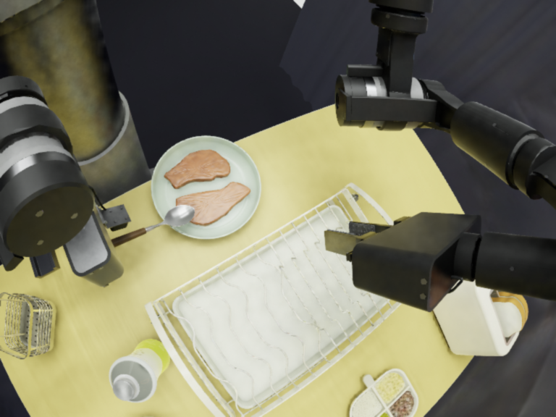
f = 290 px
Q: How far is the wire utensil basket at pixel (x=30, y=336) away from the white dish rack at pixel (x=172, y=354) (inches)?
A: roughly 9.6 inches
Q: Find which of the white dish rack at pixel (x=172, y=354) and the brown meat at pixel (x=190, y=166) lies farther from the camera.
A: the brown meat
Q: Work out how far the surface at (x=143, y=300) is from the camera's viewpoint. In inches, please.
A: roughly 17.5 inches
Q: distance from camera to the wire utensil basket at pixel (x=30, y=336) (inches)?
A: roughly 11.4 inches
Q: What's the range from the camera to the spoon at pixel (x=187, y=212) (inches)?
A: roughly 18.3 inches
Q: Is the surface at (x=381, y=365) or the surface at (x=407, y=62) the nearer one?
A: the surface at (x=407, y=62)
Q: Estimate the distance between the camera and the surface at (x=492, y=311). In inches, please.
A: roughly 17.4 inches
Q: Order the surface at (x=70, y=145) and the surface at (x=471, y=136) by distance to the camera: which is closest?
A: the surface at (x=70, y=145)
